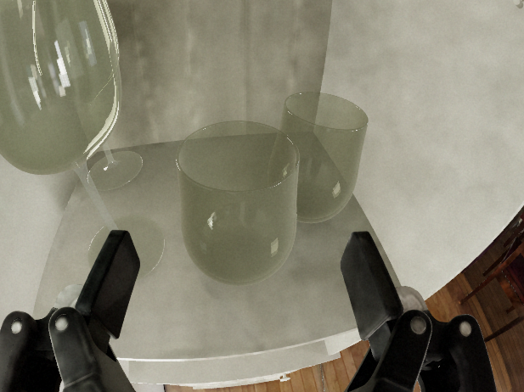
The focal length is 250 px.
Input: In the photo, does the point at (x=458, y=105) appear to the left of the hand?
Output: no
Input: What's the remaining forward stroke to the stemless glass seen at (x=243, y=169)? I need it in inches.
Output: approximately 3.6 in
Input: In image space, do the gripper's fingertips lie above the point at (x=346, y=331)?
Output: yes
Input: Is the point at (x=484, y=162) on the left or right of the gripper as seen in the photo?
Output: right
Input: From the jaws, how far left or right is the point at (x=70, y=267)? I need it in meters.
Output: 0.166 m left
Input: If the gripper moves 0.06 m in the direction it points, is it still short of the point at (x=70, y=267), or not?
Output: no
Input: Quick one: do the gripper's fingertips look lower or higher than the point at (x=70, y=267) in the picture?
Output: higher
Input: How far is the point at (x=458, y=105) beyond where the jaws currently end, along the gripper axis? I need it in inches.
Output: approximately 1.8 in
